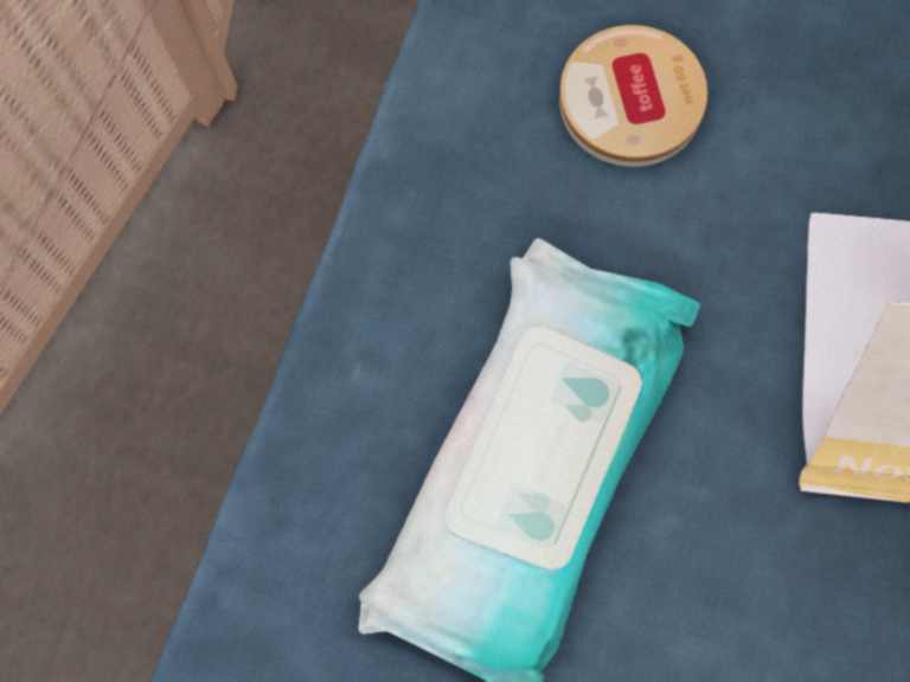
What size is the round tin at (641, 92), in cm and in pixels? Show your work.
Physical size ≈ 7.9 cm
Edge pixels: (559, 92), (707, 92)
Apparent size = 707 - 559 = 148 px
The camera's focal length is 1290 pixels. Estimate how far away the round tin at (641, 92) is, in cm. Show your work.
Distance from the camera = focal length · physical size / apparent size = 1290 · 7.9 / 148 = 68.9 cm
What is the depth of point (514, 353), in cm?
61.0
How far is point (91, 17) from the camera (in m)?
1.167
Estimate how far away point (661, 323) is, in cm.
63.9
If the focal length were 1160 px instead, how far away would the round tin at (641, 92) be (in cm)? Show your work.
Distance from the camera = focal length · physical size / apparent size = 1160 · 7.9 / 148 = 61.9 cm
